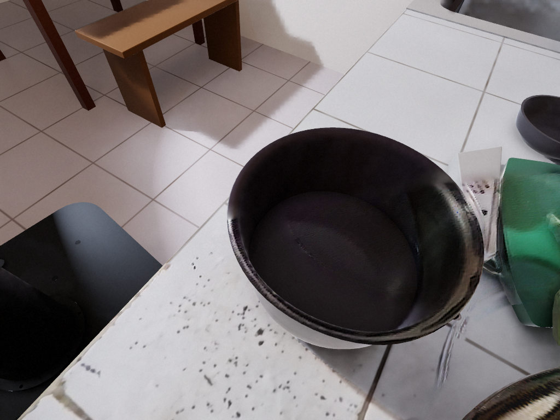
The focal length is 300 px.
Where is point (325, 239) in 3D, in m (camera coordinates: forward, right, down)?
(0.278, 0.042, 0.027)

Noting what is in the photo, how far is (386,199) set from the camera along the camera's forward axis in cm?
28.8

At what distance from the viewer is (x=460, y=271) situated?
0.197m

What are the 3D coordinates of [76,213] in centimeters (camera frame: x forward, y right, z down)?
(84.5, -57.2, 0.8)

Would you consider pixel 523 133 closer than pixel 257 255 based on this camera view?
No

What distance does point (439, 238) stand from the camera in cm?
24.0

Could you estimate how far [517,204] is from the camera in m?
0.307

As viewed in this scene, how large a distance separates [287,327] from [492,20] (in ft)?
4.005

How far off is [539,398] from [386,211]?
194 millimetres

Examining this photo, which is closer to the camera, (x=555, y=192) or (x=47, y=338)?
(x=555, y=192)

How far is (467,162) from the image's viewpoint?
35.0 cm

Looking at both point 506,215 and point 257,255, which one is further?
point 506,215

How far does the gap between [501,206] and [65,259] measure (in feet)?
2.970

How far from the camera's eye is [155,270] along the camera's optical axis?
2.493 feet

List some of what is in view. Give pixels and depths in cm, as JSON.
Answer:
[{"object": "metallic pot", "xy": [507, 386], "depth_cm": 12.5}, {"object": "black pot", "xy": [348, 243], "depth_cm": 27.7}]

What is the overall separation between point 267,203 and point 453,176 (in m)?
0.230

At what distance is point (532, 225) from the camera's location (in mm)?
288

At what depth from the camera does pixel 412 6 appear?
661 millimetres
